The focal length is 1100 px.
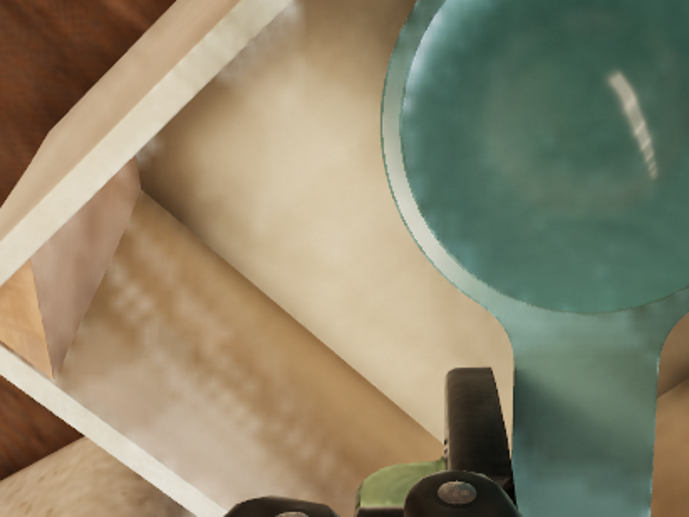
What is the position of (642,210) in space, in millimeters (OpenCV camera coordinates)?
(50, -8, 183)

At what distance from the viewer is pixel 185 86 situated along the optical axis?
0.133m

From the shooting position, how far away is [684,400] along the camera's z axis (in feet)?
0.729

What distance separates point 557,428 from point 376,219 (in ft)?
0.194

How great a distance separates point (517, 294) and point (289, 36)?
0.062 m

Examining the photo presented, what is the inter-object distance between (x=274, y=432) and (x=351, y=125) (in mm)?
57

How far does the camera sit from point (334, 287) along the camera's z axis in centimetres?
21.8

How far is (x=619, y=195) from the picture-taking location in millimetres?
185

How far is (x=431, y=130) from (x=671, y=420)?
87 millimetres

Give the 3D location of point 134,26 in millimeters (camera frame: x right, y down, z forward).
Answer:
(-37, -41, 196)

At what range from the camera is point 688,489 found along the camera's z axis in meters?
0.205

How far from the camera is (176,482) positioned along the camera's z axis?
16.6 centimetres

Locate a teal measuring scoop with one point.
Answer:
[609, 36]

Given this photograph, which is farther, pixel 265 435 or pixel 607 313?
pixel 265 435

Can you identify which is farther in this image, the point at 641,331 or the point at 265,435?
the point at 265,435

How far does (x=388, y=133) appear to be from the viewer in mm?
162

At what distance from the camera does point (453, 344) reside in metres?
0.224

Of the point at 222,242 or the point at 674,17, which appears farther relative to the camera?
the point at 222,242
